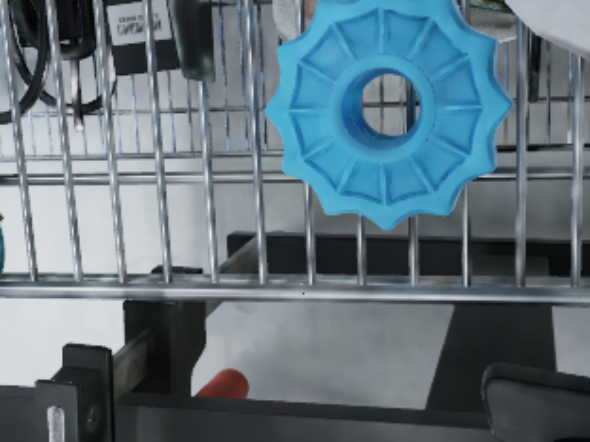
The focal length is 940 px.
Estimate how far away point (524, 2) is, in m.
0.274
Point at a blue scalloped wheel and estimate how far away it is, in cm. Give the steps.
Position in the image: (360, 40)
Edges: (280, 79), (497, 130)
Size in pixels = sqrt((497 - 280)^2 + (130 - 79)^2) = 223 px
Real size: about 7.4 cm
Depth = focal length * real size / size in pixels = 940 * 7.4 / 223 = 31.2 cm
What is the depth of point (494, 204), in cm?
103.9
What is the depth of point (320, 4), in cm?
31.1
